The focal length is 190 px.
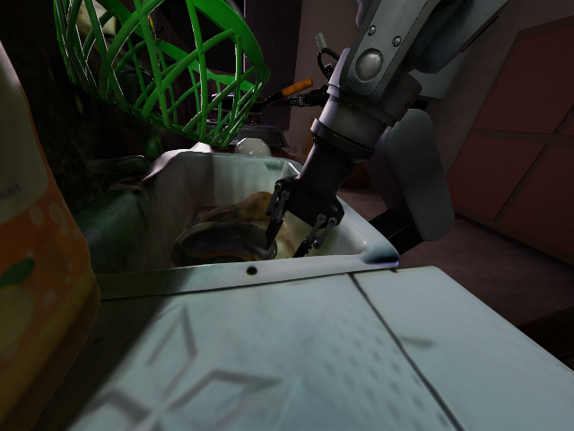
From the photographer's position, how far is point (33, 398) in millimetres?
72

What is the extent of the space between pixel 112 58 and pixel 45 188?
85mm

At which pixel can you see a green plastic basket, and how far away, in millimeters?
(218, 12), 115 millimeters

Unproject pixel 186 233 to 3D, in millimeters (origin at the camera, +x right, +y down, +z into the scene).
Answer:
(-183, 32, 346)

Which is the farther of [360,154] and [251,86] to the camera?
[251,86]

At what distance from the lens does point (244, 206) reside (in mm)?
527

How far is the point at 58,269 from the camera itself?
82 millimetres

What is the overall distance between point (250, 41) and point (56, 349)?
202mm

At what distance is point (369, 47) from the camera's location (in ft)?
0.39

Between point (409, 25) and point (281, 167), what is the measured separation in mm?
492

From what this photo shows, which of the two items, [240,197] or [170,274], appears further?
[240,197]

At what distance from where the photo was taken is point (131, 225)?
24.1 centimetres

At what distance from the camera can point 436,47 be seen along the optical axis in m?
0.13

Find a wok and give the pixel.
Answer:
(292,91)

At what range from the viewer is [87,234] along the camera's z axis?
181 millimetres

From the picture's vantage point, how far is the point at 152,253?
0.28m

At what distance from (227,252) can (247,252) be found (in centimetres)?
3.8

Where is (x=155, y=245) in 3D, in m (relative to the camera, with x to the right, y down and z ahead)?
(-0.207, 0.047, 0.300)

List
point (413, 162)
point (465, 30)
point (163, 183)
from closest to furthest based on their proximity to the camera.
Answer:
1. point (465, 30)
2. point (163, 183)
3. point (413, 162)
